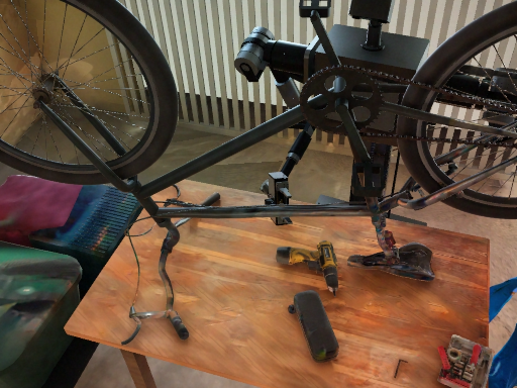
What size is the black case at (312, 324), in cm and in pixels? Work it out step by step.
Real span ≈ 22.4 cm
Edge pixels: (299, 292), (327, 361)
Span in pixels = √((327 − 299)² + (361 − 292)²) = 74 px
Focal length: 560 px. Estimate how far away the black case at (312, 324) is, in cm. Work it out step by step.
Depth = focal length × real span / span in pixels = 560 × 22.4 / 74 = 169.5 cm
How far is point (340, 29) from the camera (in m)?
1.731
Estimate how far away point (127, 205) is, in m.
2.151
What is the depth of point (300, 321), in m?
1.634
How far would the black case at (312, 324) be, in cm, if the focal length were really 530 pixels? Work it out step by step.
Depth = focal length × real span / span in pixels = 530 × 22.4 / 74 = 160.4 cm
